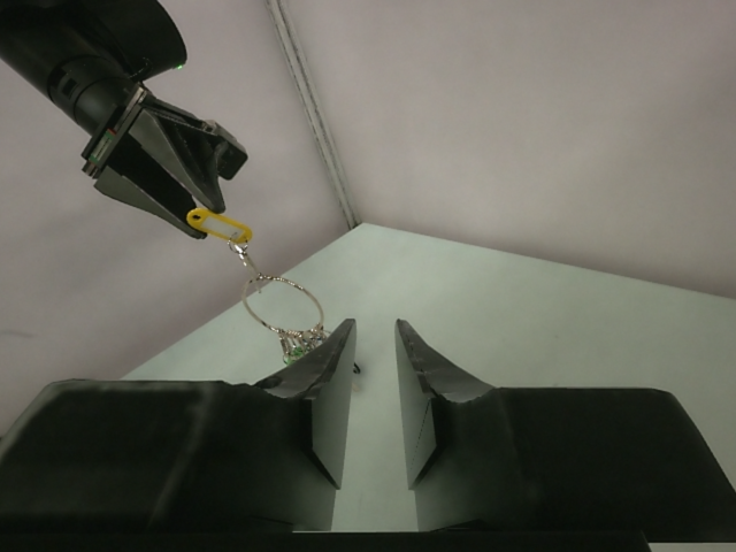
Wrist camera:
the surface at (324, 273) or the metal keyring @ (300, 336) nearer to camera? the metal keyring @ (300, 336)
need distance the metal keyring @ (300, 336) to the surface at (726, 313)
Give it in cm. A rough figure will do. approx. 43 centimeters
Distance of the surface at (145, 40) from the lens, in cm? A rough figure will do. approx. 27 centimeters
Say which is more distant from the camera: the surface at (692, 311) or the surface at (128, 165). the surface at (692, 311)
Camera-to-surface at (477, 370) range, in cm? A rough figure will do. approx. 31 centimeters
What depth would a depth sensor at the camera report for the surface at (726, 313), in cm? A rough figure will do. approx. 27 centimeters
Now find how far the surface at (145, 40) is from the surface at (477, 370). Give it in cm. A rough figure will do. approx. 44 centimeters
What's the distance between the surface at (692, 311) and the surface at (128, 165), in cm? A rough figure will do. approx. 54 centimeters
